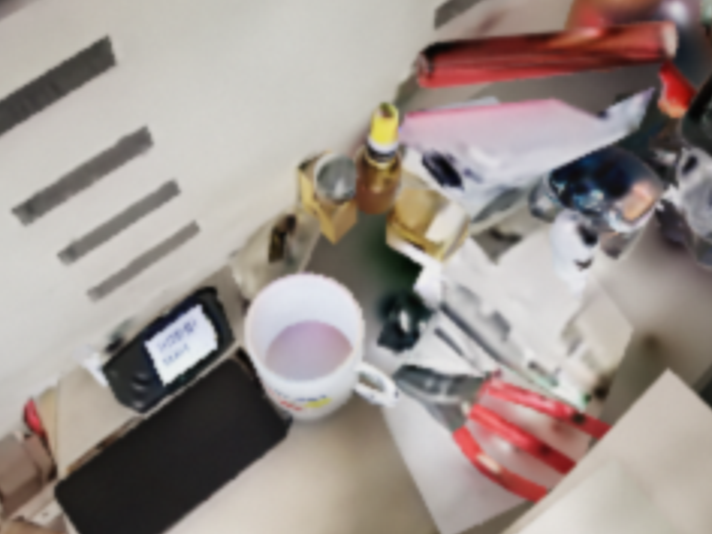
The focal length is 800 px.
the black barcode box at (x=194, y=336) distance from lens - 24 inches.
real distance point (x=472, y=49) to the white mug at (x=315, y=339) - 10 inches.
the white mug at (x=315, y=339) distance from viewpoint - 25 inches.
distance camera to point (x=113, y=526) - 23 inches.
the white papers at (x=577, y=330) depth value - 25 inches.
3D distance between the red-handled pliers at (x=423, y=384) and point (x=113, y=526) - 10 inches.
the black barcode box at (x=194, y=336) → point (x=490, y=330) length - 9 inches.
